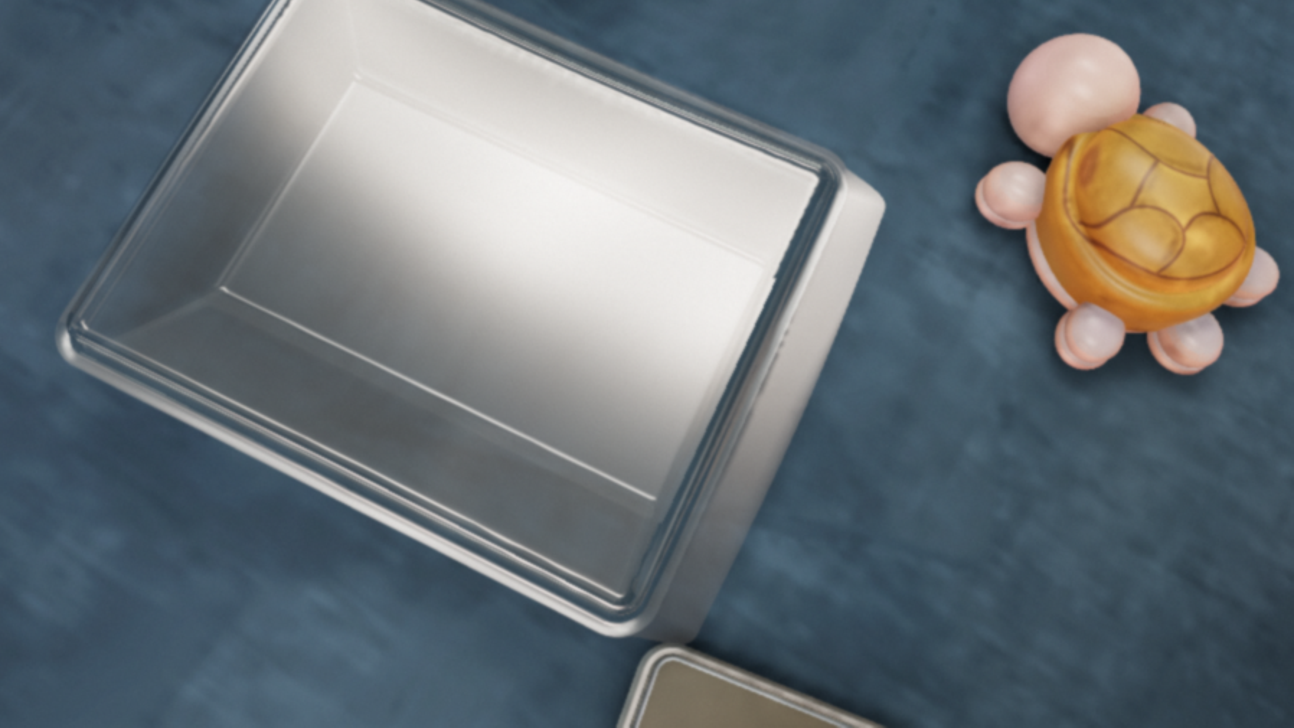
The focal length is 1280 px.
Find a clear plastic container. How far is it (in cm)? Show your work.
Pixel: (411, 139)
Opposite edges: (184, 126), (795, 432)
Size in pixels = √((795 - 184)² + (432 - 126)²) = 683 px
Physical size ≈ 14.9 cm
Depth = focal length × physical size / size in pixels = 1280 × 14.9 / 683 = 27.9 cm
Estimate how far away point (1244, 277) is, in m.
0.29
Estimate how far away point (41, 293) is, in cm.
30.5
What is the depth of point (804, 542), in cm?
28.9
